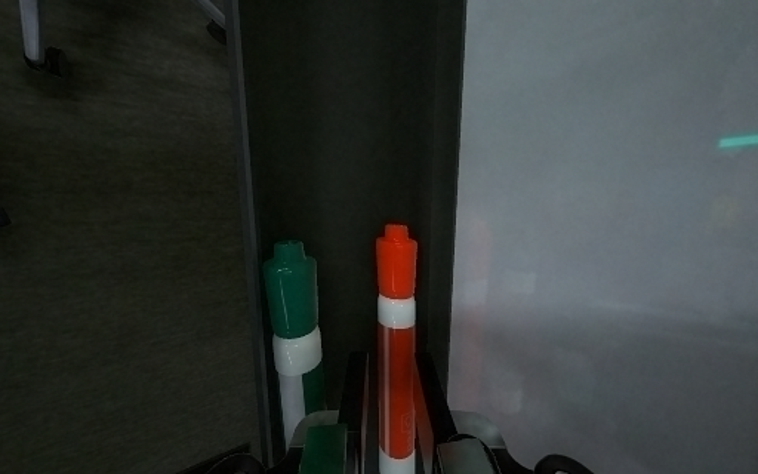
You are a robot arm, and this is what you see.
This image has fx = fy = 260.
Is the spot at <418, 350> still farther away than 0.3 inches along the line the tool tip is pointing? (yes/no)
yes

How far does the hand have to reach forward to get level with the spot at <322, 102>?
About 0.2 inches.

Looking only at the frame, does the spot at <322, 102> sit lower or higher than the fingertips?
The spot at <322, 102> is higher in the frame.

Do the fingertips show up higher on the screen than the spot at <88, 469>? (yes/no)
Yes.

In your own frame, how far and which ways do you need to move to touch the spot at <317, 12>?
Roughly 1.0 inches left, 5.3 inches up and 0.2 inches forward.

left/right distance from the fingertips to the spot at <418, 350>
My estimate is 0.6 inches right.

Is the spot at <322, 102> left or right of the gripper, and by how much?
Maybe 1.0 inches left.

